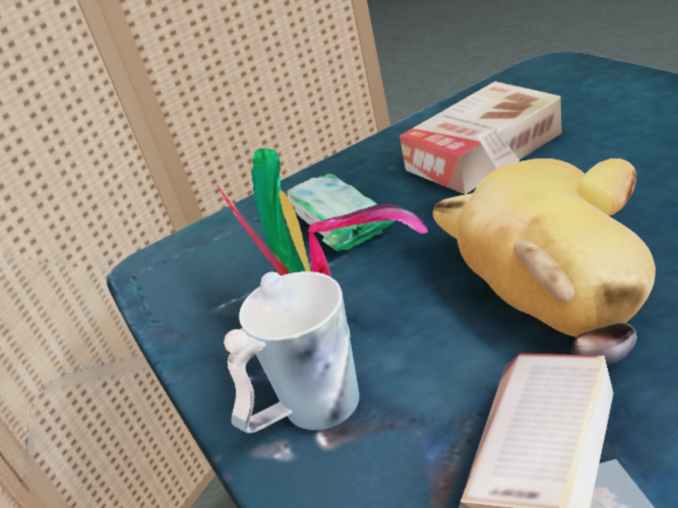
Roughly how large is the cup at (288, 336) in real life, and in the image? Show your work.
Real size ≈ 12.1 cm
Opposite edges: (282, 275), (297, 425)
Apparent size = √((297 - 282)² + (425 - 275)²) = 151 px
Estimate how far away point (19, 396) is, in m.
1.11
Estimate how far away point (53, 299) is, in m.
1.13
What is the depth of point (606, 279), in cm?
52.4
